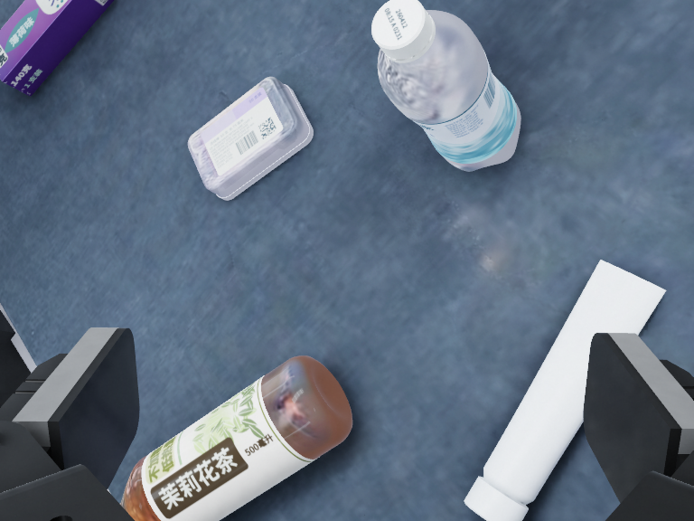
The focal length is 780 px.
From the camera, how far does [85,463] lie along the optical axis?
0.120m

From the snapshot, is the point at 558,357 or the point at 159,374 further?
the point at 159,374

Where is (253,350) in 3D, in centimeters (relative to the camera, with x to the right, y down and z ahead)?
(-7.1, 6.9, 59.3)

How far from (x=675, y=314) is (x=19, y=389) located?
1.394ft

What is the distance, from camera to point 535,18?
0.554m

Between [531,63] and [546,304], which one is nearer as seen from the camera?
[546,304]

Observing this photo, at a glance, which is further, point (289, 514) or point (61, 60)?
point (61, 60)

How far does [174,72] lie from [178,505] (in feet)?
1.240

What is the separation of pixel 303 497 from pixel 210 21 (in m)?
0.417

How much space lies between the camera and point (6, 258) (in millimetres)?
735

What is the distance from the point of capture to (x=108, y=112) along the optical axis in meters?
0.721

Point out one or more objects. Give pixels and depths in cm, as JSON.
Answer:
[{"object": "brown tea bottle", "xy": [217, 483], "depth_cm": 51.0}, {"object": "clear plastic box", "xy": [252, 120], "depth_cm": 61.2}, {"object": "clear water bottle", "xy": [434, 97], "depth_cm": 43.1}]

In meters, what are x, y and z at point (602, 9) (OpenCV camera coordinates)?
(0.175, -0.172, 0.534)

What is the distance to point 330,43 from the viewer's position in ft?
2.060

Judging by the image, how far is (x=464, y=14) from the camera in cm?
58.0

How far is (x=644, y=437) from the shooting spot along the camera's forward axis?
4.62 inches

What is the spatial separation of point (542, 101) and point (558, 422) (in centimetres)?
22.0

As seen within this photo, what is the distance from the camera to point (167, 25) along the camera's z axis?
71.3 cm
